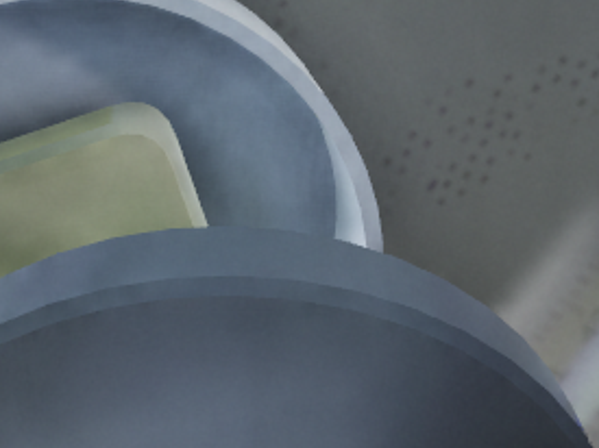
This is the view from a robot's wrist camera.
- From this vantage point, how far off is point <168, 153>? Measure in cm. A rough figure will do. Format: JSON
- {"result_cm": 11}
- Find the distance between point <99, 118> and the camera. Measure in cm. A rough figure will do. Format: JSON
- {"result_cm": 11}
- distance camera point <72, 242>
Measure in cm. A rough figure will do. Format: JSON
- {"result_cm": 11}
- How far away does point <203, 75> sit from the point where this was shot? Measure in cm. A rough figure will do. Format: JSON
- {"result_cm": 12}
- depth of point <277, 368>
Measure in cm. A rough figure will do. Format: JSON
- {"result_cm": 8}
